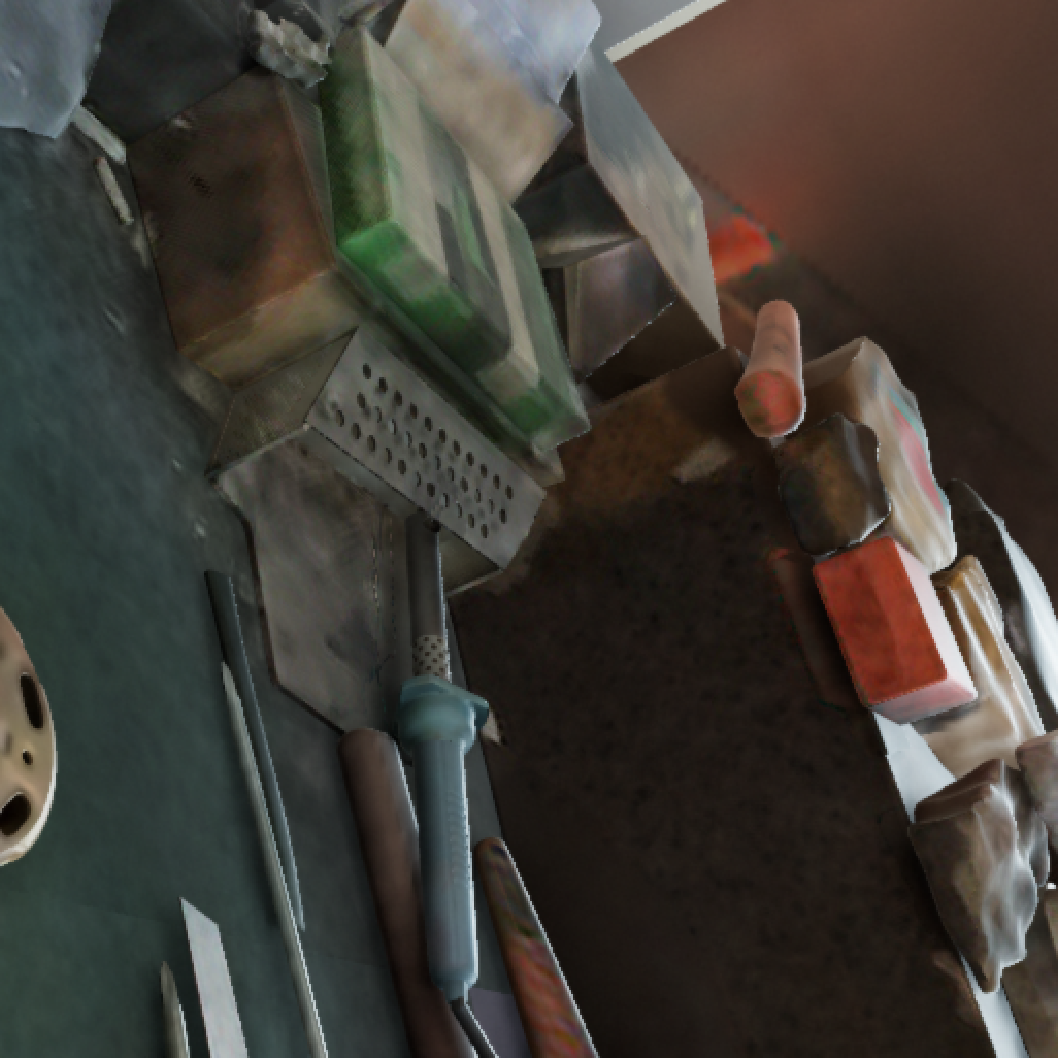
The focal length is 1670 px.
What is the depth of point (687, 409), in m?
0.69
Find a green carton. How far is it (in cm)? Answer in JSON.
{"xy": [388, 143], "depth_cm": 60.0}
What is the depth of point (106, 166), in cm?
60.2
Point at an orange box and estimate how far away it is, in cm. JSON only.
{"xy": [912, 625], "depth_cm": 58.2}
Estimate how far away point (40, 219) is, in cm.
55.5
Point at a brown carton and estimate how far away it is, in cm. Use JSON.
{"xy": [260, 149], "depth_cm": 59.6}
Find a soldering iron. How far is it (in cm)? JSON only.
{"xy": [442, 722], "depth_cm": 58.6}
